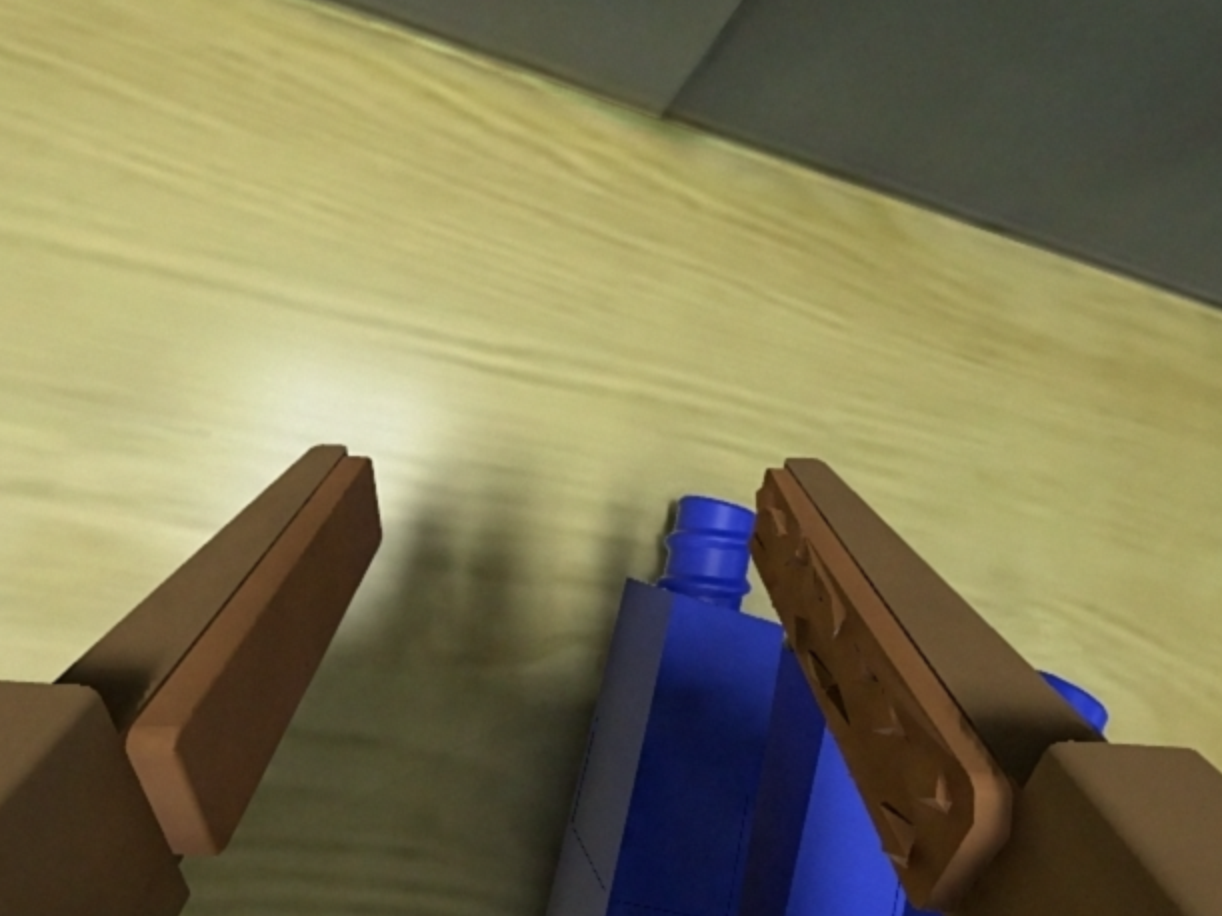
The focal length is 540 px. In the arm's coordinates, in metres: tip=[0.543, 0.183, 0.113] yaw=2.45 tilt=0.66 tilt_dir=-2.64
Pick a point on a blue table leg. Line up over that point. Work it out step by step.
Blue table leg: at (641, 907)
Spot straight below the gripper: (476, 504)
Gap right in the picture ≈ 0.035 m
Gap up in the picture ≈ -0.080 m
Picture right, in the arm's axes = (cos(yaw), sin(yaw)) = (cos(2.45), sin(2.45)) = (-0.770, 0.638)
Picture up, in the arm's axes = (-sin(yaw), cos(yaw)) = (-0.638, -0.770)
Move = gap right × picture right + gap up × picture up = 0.035 × (-0.770, 0.638) + (-0.080) × (-0.638, -0.770) = (0.024, 0.084) m
New position = tip + move = (0.543, 0.183) + (0.024, 0.084) = (0.567, 0.267) m
Length of the move = √(0.024² + 0.084²) = 0.087 m
Lined up before the move (within 0.02 m)? 0.087 ≥ 0.02, so no
